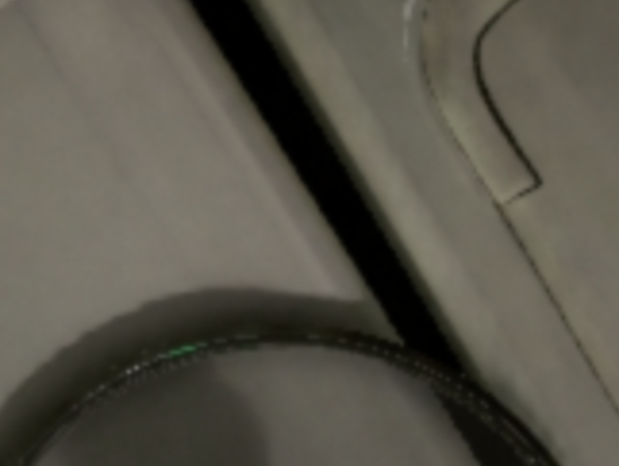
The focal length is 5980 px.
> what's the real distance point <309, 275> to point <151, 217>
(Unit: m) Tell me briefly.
Straight-line distance, point <309, 275> to point <151, 217>: 0.05 metres.
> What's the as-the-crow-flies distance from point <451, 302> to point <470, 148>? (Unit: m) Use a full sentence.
Measured in 3D, the distance from point <451, 302> to point <470, 148> is 0.04 metres.
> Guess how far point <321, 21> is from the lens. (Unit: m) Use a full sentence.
Point <321, 21> appears at a camera distance of 1.67 metres.
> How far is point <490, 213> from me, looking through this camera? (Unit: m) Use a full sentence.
From the lens, point <490, 213> is about 1.67 metres away.
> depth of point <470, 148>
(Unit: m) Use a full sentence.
The camera sees point <470, 148> at a depth of 1.67 metres.
